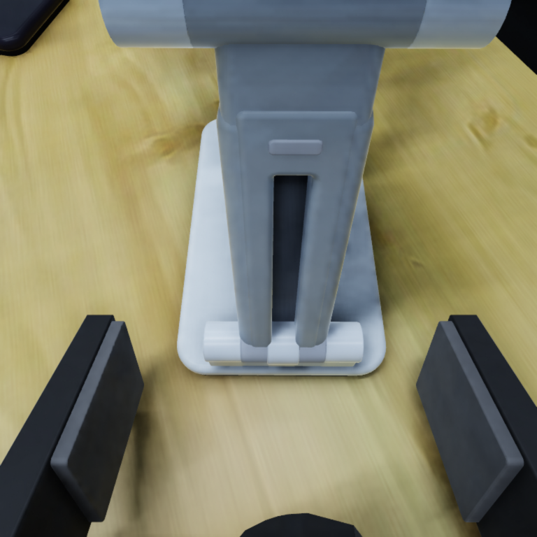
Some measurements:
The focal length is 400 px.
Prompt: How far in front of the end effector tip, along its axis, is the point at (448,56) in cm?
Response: That'd be 15.9 cm.

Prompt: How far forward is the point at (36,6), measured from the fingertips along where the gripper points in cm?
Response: About 18.1 cm.

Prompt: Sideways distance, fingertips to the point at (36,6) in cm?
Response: That's 12.7 cm left.

